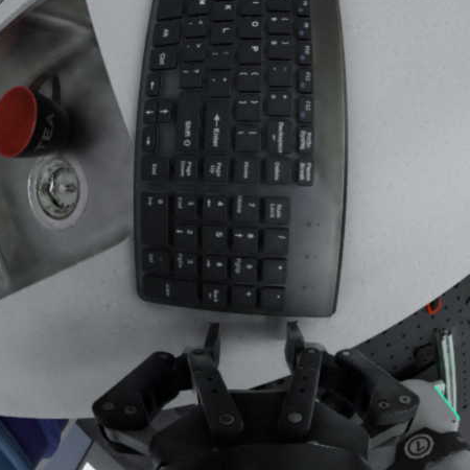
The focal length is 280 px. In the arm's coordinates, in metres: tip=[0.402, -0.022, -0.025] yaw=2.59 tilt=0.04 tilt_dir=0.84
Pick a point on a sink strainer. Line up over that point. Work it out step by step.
Sink strainer: pixel (54, 177)
Going straight down, the gripper lands at: (252, 329)
Error right in the image ≈ -0.297 m
Error up in the image ≈ 0.115 m
Image right, in the arm's axes = (cos(yaw), sin(yaw)) = (cos(2.59), sin(2.59)) = (-0.852, 0.524)
Image up, in the arm's axes = (-sin(yaw), cos(yaw)) = (-0.524, -0.852)
Move = error right × image right + error up × image up = -0.297 × (-0.852, 0.524) + 0.115 × (-0.524, -0.852) = (0.193, -0.254) m
New position = tip + move = (0.402, -0.022) + (0.193, -0.254) = (0.595, -0.276) m
Length of the move = √(0.193² + (-0.254)²) = 0.319 m
Lined up before the move (within 0.02 m)? 0.319 ≥ 0.02, so no
